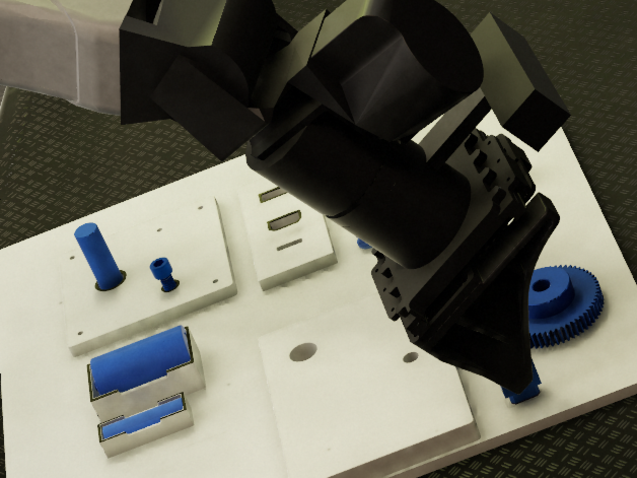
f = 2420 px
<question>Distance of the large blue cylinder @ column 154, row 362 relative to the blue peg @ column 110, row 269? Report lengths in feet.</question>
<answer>It's about 0.4 feet.</answer>
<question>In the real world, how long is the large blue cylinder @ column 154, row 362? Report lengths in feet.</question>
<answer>Best guess, 0.2 feet.</answer>
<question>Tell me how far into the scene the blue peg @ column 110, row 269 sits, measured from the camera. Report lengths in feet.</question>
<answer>I'd estimate 5.0 feet.</answer>
